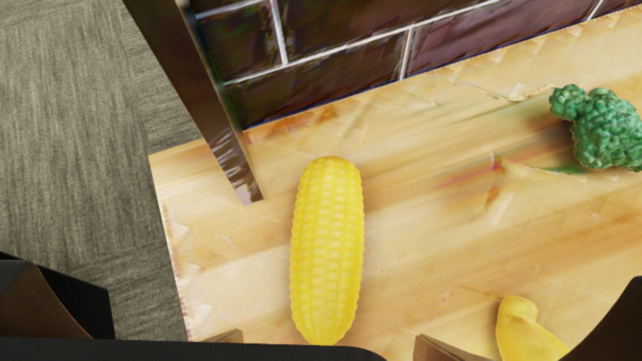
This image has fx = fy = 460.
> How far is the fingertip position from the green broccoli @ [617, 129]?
~7 inches
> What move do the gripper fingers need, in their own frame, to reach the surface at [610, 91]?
right 6 inches, up 2 inches and forward 6 inches
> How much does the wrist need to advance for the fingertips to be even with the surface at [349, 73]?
~6 inches
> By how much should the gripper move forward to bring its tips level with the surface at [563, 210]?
~4 inches
